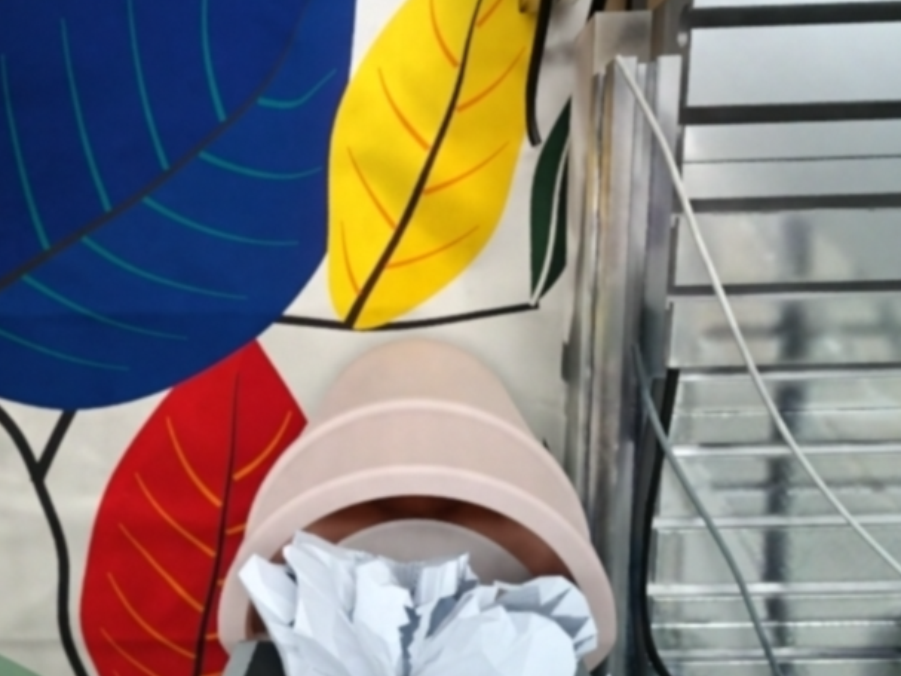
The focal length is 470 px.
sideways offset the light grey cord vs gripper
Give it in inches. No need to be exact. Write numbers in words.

Six inches to the right

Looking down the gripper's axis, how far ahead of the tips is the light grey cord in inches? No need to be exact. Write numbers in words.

Three inches

